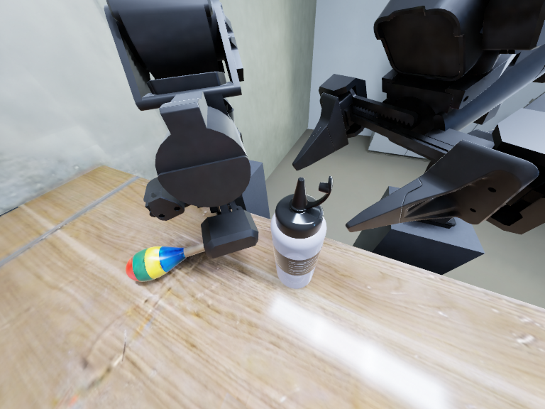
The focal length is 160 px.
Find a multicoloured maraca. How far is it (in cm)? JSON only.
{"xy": [147, 270], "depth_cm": 25.0}
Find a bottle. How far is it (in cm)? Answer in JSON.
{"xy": [306, 251], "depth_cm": 15.8}
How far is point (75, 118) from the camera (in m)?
0.500
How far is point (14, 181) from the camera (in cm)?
43.6
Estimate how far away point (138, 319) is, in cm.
24.2
